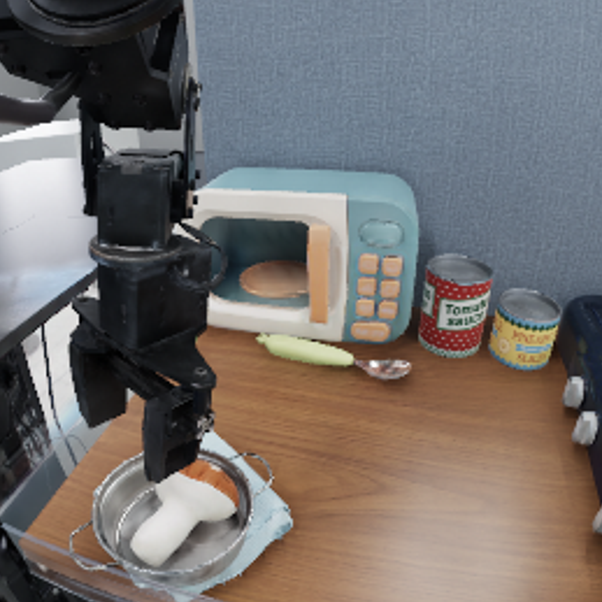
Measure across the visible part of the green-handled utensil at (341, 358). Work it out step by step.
True size ≈ 14.6 cm
Opposite edges: (258, 340), (406, 372)
Apparent size = √((406 - 258)² + (372 - 340)²) = 151 px
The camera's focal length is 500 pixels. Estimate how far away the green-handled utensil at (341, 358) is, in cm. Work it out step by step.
Depth = focal length × true size / apparent size = 500 × 14.6 / 151 = 48.3 cm
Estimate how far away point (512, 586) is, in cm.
25.2
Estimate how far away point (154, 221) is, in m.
0.193
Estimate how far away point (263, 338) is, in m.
0.497
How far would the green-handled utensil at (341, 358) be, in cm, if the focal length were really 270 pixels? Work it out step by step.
Depth = focal length × true size / apparent size = 270 × 14.6 / 151 = 26.1 cm
